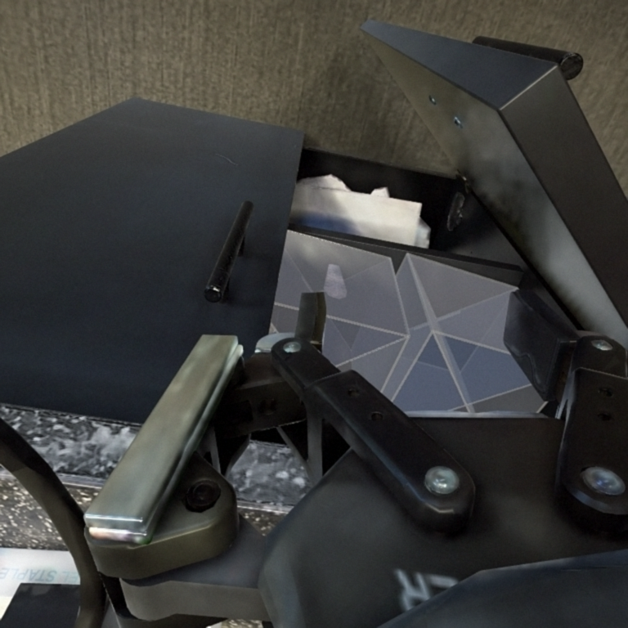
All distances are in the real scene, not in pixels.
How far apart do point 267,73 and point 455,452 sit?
3.039ft

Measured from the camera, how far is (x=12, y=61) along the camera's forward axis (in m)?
0.87

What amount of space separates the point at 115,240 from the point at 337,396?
338mm

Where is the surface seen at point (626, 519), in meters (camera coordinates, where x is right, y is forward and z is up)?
(0.047, 0.069, -0.031)

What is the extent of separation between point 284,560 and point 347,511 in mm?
13

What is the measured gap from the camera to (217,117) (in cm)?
79.6

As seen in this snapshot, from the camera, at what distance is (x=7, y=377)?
239 millimetres

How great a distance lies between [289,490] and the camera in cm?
19.9

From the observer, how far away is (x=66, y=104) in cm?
90.8

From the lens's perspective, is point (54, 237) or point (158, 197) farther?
point (158, 197)

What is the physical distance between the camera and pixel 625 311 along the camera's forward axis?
0.583 feet

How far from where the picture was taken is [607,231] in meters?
0.16

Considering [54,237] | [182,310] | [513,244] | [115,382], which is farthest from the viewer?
[513,244]

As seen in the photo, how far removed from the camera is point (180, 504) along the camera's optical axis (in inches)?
2.97

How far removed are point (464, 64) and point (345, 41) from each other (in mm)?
754

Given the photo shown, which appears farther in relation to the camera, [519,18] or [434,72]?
[519,18]

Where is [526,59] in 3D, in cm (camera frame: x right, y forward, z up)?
(7.0, 15.0, 8.4)

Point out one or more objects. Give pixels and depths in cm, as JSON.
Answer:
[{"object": "open cabinet door", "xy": [489, 87], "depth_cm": 15.6}]
